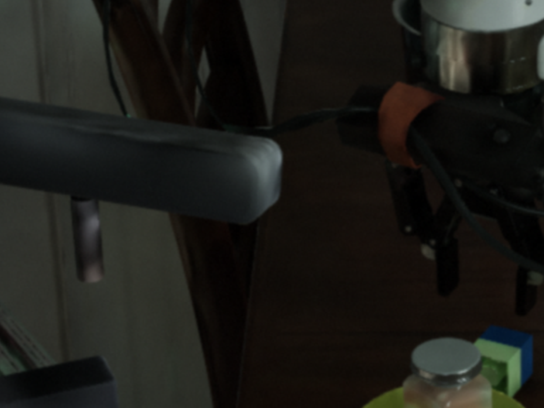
What's the depth of the surface at [119, 189] in this frame?
A. 222 centimetres B. 113 centimetres
B. 113 centimetres
What's the depth of the surface at [19, 362] in this frame?
A. 184 centimetres B. 263 centimetres C. 377 centimetres
A. 184 centimetres
What's the depth of the surface at [424, 222] in this frame?
A. 182 centimetres B. 130 centimetres C. 357 centimetres D. 255 centimetres
A. 182 centimetres
What's the depth of the surface at [175, 82] in this frame?
A. 25 centimetres B. 101 centimetres C. 51 centimetres D. 200 centimetres
D. 200 centimetres
What's the depth of the surface at [363, 331] in this frame?
A. 193 centimetres B. 412 centimetres
A. 193 centimetres
What's the depth of the surface at [311, 20] in this frame?
A. 238 centimetres B. 343 centimetres
A. 238 centimetres
